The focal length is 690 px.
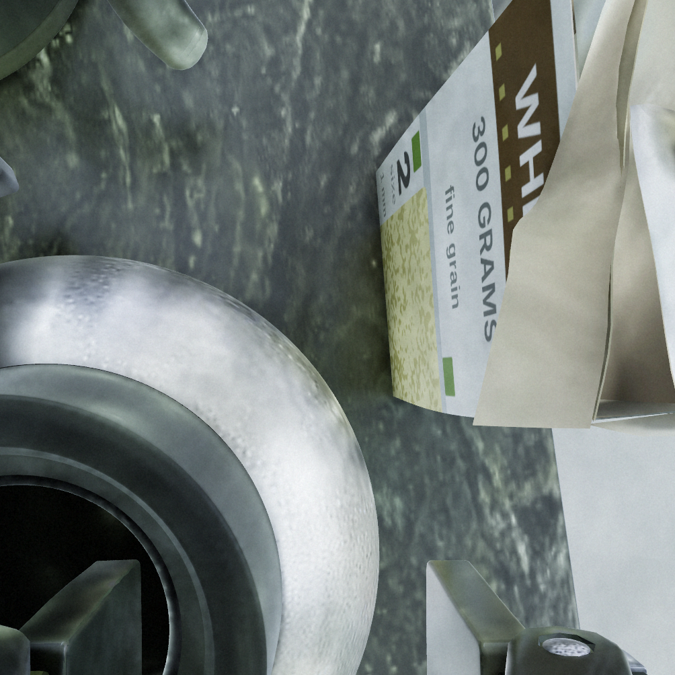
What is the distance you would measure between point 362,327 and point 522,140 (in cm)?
14.3

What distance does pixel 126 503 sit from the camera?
12.5cm

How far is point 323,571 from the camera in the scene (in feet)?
0.533

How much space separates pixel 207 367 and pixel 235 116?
0.530ft

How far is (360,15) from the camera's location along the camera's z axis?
0.979 ft

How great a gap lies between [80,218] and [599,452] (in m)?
1.135

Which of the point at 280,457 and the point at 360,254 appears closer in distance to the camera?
the point at 280,457

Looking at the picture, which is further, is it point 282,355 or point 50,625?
point 282,355

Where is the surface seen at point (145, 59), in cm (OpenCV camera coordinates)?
(-7.9, -11.5, 28.3)

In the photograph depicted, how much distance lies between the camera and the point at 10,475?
0.415 feet

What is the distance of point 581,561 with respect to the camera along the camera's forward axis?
1210 mm

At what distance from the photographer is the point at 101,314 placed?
0.523ft

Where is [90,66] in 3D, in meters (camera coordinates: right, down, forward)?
(-0.101, -0.110, 0.279)

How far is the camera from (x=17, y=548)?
253 mm

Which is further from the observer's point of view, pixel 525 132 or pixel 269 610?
pixel 525 132

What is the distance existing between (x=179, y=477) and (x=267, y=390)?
5.3cm

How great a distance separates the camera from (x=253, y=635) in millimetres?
116
